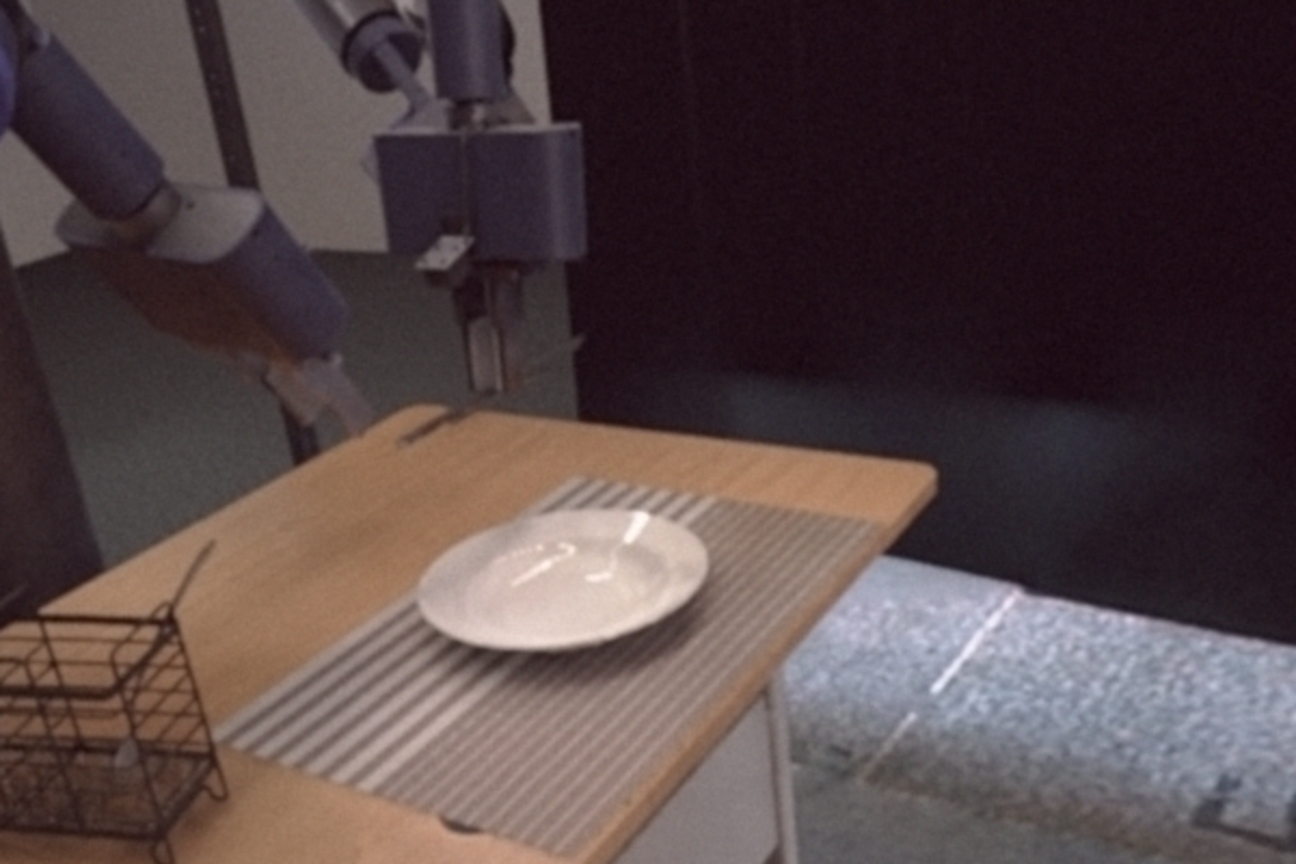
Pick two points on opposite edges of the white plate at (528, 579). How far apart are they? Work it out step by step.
Actual size ≈ 20.8 cm
Edges: (421, 579), (701, 579)
Apparent size = 701 - 421 = 280 px
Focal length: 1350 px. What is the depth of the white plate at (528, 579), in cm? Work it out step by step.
Depth = focal length × actual size / apparent size = 1350 × 20.8 / 280 = 100.3 cm
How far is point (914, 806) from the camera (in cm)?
172.3
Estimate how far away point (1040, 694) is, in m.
1.912
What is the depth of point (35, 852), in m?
0.815
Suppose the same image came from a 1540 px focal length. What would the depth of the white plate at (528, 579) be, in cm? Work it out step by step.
Depth = focal length × actual size / apparent size = 1540 × 20.8 / 280 = 114.4 cm
